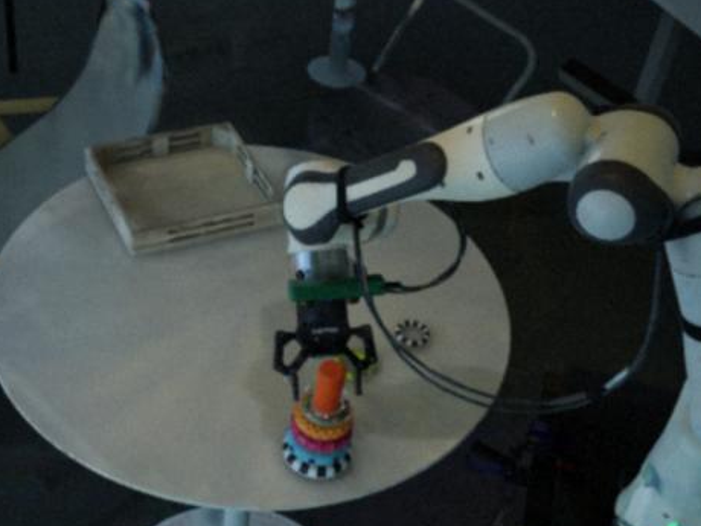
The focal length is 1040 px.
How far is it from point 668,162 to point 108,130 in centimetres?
194.4

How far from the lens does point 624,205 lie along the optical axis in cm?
117.3

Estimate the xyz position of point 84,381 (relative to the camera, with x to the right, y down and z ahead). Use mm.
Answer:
(-421, 189, 1664)

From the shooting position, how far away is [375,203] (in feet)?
4.392

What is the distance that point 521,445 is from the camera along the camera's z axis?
1698 mm

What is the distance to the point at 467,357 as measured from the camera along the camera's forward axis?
1.806 meters

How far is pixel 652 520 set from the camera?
150.5 centimetres

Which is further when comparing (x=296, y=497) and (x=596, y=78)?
(x=596, y=78)

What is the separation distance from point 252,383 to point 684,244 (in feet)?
2.500

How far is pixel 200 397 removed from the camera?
1.668 m

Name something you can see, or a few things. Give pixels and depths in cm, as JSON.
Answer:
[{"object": "clear ring", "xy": [310, 389], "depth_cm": 153.2}, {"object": "wooden tray box", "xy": [204, 185], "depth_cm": 207.6}, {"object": "magenta ring", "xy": [336, 444], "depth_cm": 153.1}]

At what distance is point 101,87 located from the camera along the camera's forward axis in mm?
2959

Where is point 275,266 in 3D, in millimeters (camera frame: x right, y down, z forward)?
(-138, 6, 1927)

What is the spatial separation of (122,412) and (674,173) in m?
0.903

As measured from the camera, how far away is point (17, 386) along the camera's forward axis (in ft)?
5.384

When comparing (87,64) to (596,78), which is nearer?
(596,78)

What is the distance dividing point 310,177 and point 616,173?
414mm

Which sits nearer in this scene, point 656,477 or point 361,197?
point 361,197
